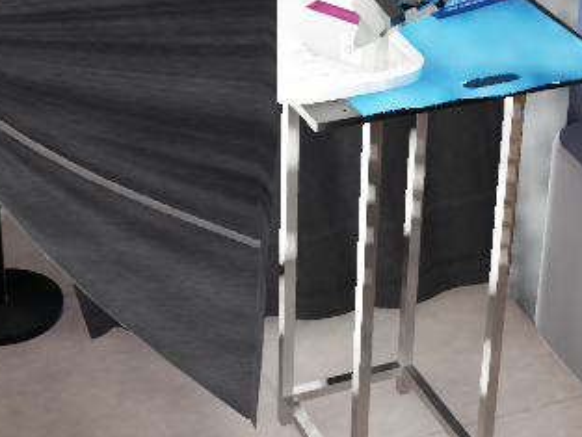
What is the true 3D distance from the surface at (309, 67) to the blue cloth at pixel (489, 41), in m? A rough figure will do. -> The surface at (309, 67) and the blue cloth at pixel (489, 41) sit about 0.3 m from each other.
Estimate how far the surface at (294, 145) lies from the surface at (326, 4) in the physical scene. Answer in m. A rough figure will do. -> As the crow flies, the surface at (326, 4) to the surface at (294, 145) is 0.3 m.
Would you say the surface at (534, 300) is behind the surface at (326, 4), depth-wise, from the camera's view? Reply YES or NO. -> YES
Pick the farther one: the surface at (287, 350) or the surface at (315, 97). -> Of the surface at (287, 350) and the surface at (315, 97), the more remote from the camera is the surface at (287, 350).
camera to the blue cloth at pixel (489, 41) distance pls
Answer in m. A rough figure will do. -> From the viewpoint of this photo, the blue cloth at pixel (489, 41) is 2.3 m away.
The surface at (501, 294) — depth, in m? A rough figure will do. -> The surface at (501, 294) is at a depth of 2.5 m.
Work out how far the surface at (294, 145) is from the camera's viewpoint. Answer in m. A rough figure will do. -> Seen from the camera, the surface at (294, 145) lies at a depth of 2.5 m.
So how far away from us is the surface at (309, 67) in this picture, in m? A rough figure will do. -> The surface at (309, 67) lies at roughly 2.2 m from the camera.
